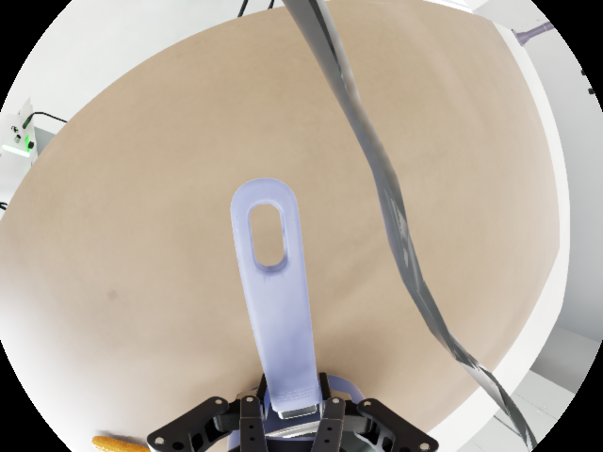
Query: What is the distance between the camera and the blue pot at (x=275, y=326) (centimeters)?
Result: 9.4 cm.
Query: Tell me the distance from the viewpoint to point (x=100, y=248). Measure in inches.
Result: 6.0 in.
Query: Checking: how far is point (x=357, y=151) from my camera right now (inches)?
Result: 7.8 in.
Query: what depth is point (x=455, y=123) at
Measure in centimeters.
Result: 22.6 cm.
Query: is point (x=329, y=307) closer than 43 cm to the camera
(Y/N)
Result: Y.
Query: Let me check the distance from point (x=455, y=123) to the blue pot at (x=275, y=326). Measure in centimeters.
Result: 31.5 cm.
